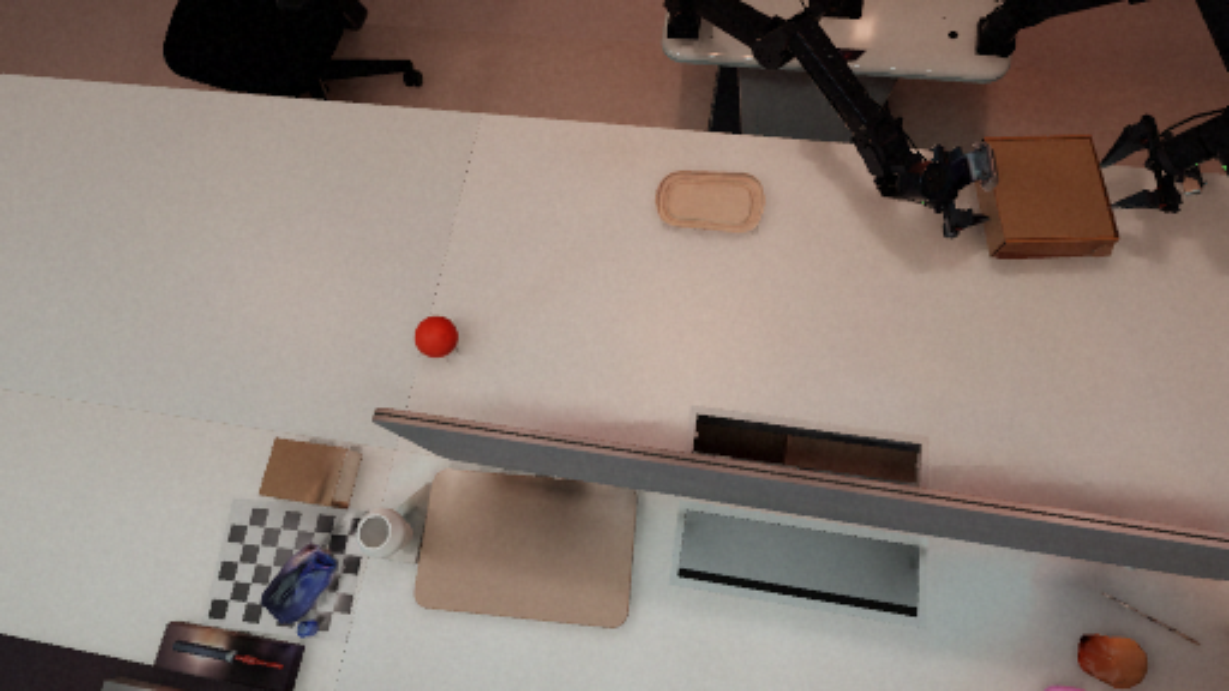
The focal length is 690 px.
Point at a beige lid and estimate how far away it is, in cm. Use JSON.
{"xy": [709, 200], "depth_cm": 129.5}
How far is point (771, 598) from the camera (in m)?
1.080
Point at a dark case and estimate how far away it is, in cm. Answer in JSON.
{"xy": [162, 661], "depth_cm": 110.3}
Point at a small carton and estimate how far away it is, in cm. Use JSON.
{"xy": [284, 478], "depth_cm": 114.5}
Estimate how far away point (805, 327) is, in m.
1.213
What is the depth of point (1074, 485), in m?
1.092
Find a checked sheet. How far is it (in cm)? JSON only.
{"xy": [246, 557], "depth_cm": 117.4}
